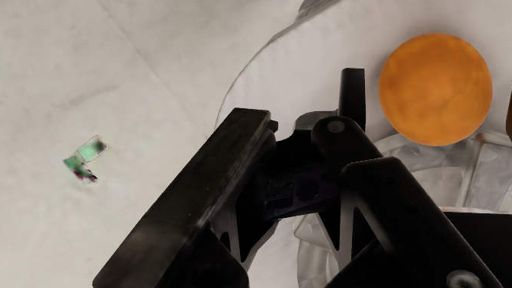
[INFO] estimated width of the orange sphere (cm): 3.9
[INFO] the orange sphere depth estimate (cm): 17.1
